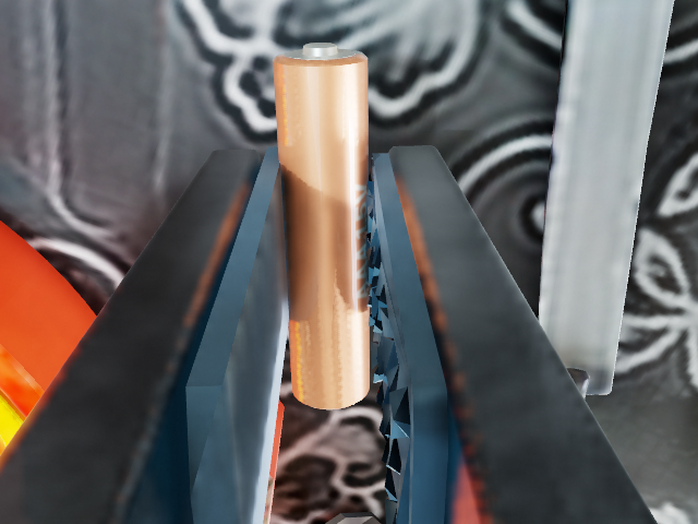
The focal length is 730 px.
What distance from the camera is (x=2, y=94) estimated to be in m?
0.115

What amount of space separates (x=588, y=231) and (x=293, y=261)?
58 millimetres

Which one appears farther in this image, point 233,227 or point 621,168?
point 621,168

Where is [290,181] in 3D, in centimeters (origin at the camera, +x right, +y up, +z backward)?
(-0.6, 0.9, -8.1)

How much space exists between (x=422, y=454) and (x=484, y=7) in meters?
0.086

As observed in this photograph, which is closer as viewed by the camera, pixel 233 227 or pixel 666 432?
pixel 233 227

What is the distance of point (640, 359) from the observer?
0.136 metres

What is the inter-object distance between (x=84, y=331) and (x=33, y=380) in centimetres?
1.9

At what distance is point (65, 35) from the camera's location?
0.111 meters

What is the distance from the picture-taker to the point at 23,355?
0.354 feet

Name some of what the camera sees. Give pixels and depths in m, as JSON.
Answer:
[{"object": "knife", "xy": [590, 171], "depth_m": 0.116}, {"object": "copper-coloured battery", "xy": [325, 329], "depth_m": 0.087}]

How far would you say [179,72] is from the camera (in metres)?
0.114

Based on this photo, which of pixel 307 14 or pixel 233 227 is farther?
pixel 307 14

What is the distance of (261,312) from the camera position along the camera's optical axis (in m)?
0.060

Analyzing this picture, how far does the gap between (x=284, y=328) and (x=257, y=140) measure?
0.150 feet

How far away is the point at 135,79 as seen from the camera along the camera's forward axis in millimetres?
114

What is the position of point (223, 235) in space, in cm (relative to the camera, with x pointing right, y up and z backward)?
(-1.1, 0.2, -6.2)

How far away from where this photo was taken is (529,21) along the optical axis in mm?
111
